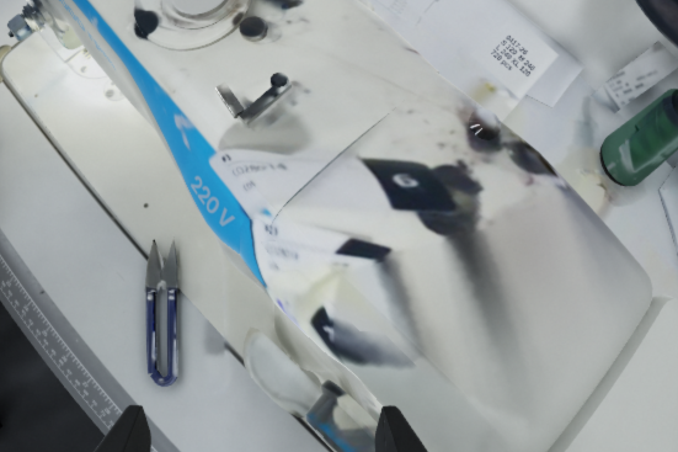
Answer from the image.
> Camera view: the spot at 519,122 left or right of the gripper?
Looks like right.
> Relative to where the hand is now, is the spot at 532,425 left or right?
Confirmed: right.
> In the tool frame, where vertically is the spot at 532,425 compared with the gripper's line of pointing?
Nudge it 5.2 cm down.
